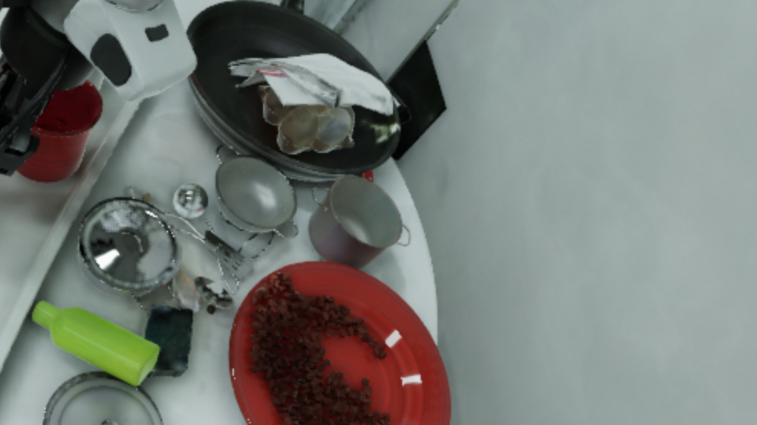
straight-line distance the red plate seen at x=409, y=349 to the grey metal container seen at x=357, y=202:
18.7 centimetres
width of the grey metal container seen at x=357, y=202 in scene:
10.9 centimetres
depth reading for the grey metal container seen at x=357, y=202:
72.8 centimetres
